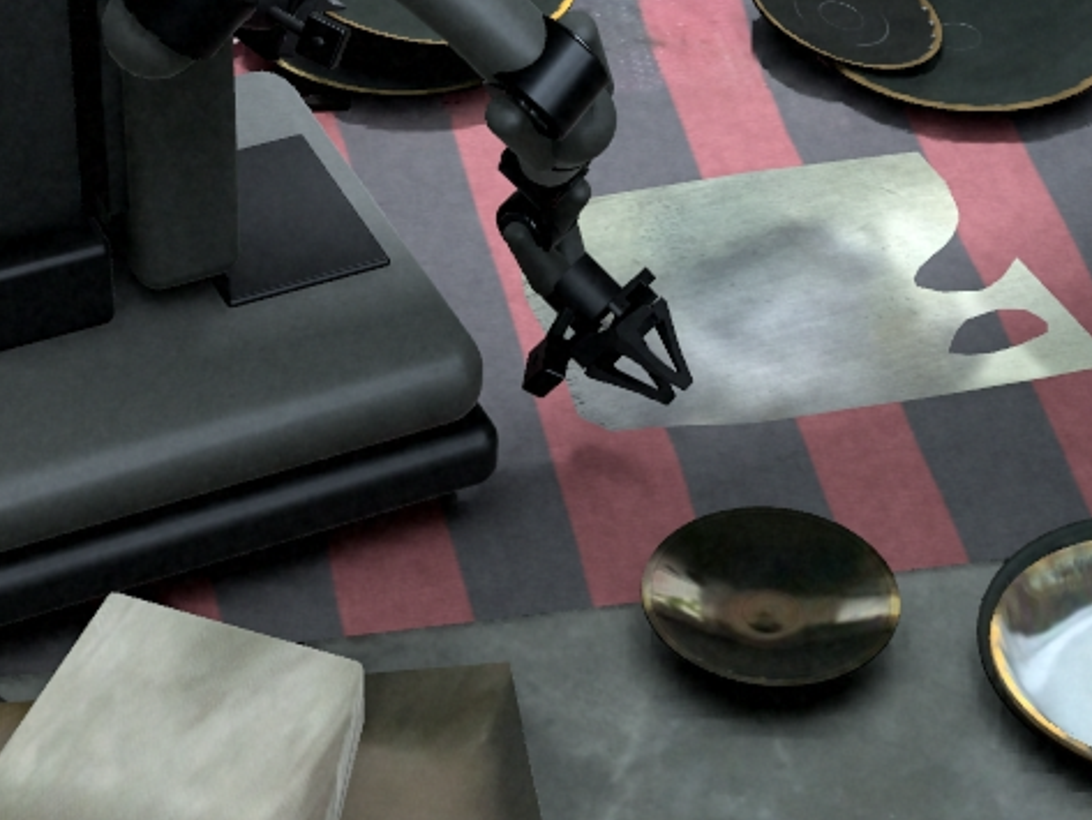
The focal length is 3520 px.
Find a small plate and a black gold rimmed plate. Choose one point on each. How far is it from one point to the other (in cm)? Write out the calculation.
Small plate: pixel (739, 601), depth ≈ 296.3 cm
Black gold rimmed plate: pixel (1005, 31), depth ≈ 366.3 cm
Difference across the image ≈ 63.2 cm
Depth difference = 366.3 - 296.3 = 70.0 cm
Straight-line distance = sqrt(difference across the image^2 + depth difference^2) = sqrt(63.2^2 + 70.0^2) = 94.3 cm
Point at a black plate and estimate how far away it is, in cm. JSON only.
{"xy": [855, 21], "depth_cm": 362.8}
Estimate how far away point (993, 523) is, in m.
3.096
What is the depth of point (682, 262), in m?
3.353
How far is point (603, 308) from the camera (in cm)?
304.7
